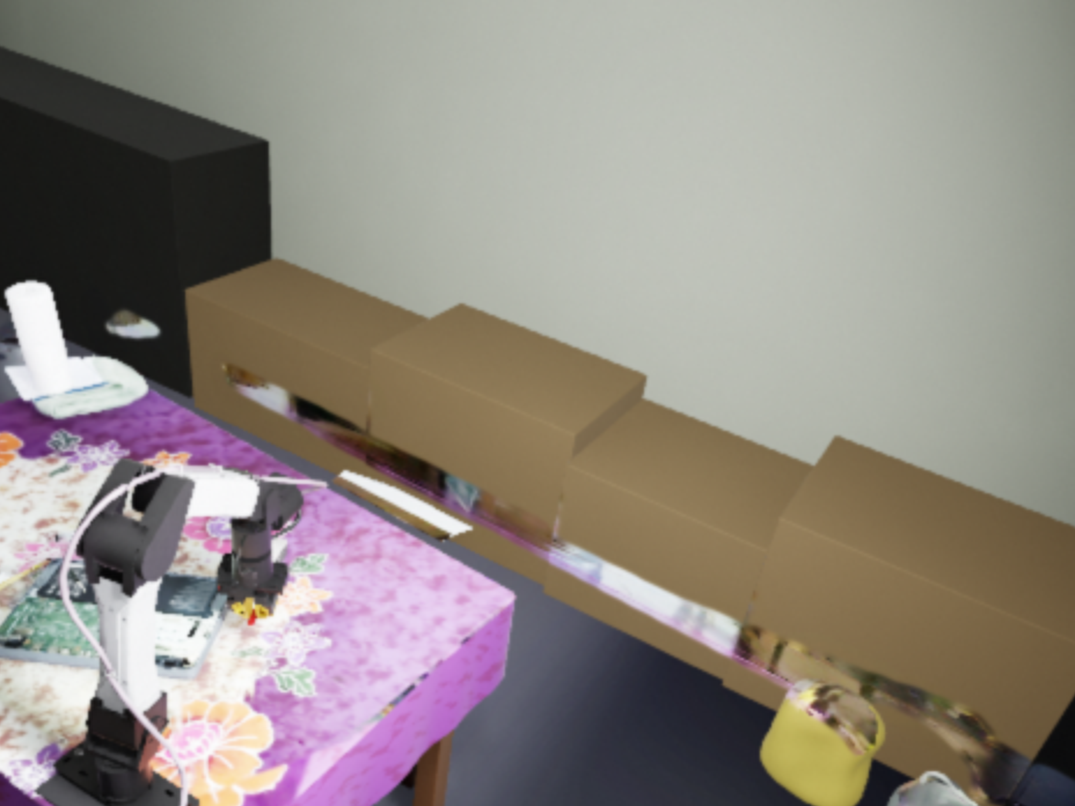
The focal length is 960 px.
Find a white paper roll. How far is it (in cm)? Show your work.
Location: (26, 302)
Endpoints: (25, 282), (57, 393)
Size in pixels = √((57 − 25)² + (393 − 282)²) = 116 px
Actual size ≈ 22.4 cm
Depth = focal length × actual size ÷ size in pixels = 960 × 22.4 ÷ 116 = 185.4 cm
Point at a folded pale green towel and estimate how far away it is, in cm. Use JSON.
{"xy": [130, 385], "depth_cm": 203.3}
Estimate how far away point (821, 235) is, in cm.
258.7
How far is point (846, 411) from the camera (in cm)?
277.6
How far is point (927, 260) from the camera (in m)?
2.49
